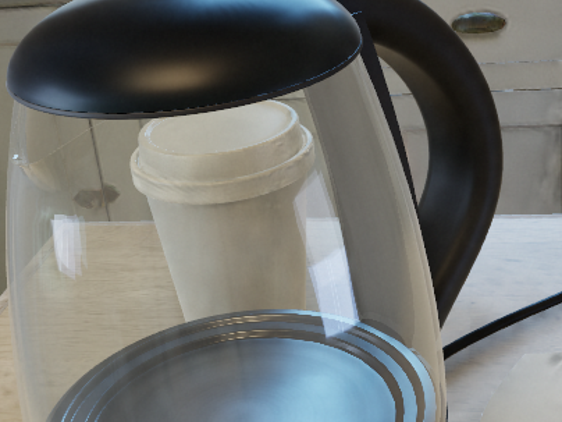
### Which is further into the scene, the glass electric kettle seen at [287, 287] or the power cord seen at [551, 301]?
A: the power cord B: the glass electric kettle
A

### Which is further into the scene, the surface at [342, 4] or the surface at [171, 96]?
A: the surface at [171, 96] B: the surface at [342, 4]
B

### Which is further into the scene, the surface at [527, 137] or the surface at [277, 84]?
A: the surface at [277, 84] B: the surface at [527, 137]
B

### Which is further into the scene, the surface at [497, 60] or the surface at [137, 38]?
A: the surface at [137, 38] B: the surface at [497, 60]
B

